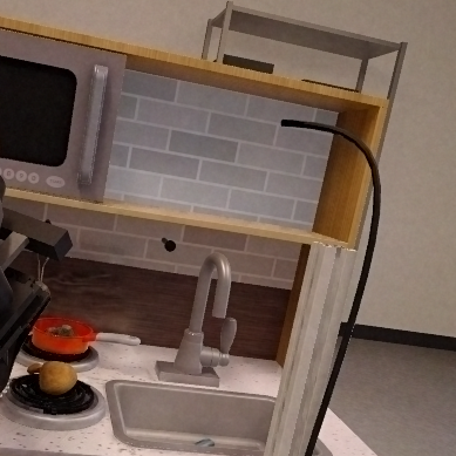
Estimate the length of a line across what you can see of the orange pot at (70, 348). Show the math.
True size ≈ 14.0 cm
Edge pixels: (33, 335), (129, 335)
Apparent size = 129 - 33 = 96 px
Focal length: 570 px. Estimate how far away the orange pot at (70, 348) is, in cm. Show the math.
Distance from the camera = focal length * true size / apparent size = 570 * 14.0 / 96 = 83.1 cm
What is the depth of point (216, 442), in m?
0.810
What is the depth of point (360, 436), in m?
2.268
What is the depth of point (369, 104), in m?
0.794
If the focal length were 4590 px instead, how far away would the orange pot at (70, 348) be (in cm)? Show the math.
Distance from the camera = focal length * true size / apparent size = 4590 * 14.0 / 96 = 669.4 cm
